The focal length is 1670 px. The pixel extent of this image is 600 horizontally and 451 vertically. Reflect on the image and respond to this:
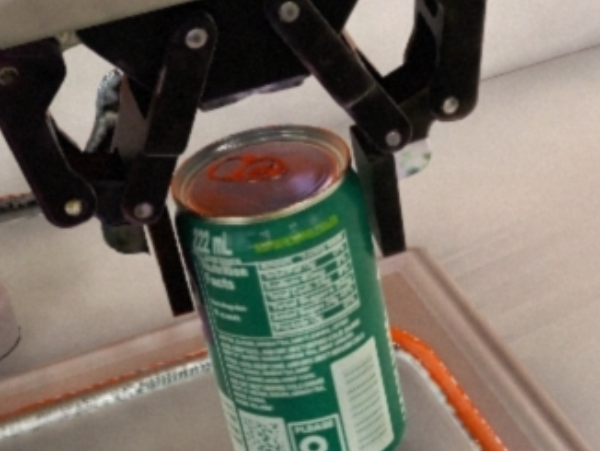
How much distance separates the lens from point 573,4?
83.9cm

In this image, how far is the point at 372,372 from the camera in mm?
505

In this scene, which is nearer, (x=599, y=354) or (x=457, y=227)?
(x=599, y=354)

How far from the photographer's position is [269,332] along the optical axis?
485 millimetres

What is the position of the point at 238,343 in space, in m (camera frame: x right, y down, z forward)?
(-0.018, 0.035, 0.491)

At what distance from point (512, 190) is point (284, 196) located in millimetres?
289

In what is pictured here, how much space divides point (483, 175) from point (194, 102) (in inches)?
13.31

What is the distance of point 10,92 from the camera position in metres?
0.432

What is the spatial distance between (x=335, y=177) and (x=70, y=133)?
32.1 centimetres

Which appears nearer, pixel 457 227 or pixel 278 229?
pixel 278 229

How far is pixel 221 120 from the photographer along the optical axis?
2.639 feet

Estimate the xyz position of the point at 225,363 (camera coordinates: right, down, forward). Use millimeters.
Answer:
(-22, 41, 501)

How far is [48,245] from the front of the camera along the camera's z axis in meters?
0.770

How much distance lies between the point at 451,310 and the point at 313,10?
25.7 cm

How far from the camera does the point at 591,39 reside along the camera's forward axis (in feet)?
2.795

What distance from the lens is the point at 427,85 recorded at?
47.5 cm

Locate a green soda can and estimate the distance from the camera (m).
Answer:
(308, 420), 0.501 m
